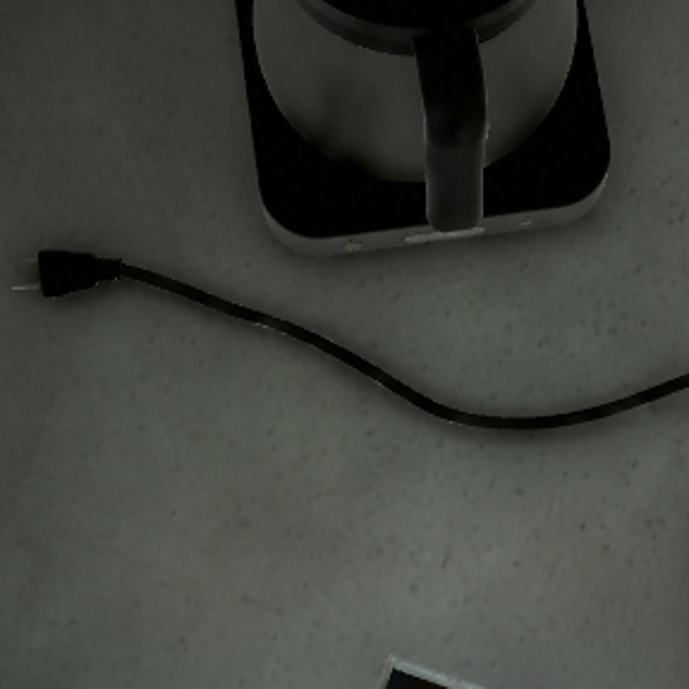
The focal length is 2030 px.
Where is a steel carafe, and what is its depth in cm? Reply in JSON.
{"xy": [381, 87], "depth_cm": 88.8}
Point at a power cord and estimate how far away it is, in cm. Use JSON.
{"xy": [72, 269], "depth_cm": 99.1}
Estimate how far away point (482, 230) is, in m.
1.004
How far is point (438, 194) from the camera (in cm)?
88.8
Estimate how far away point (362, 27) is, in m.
0.837
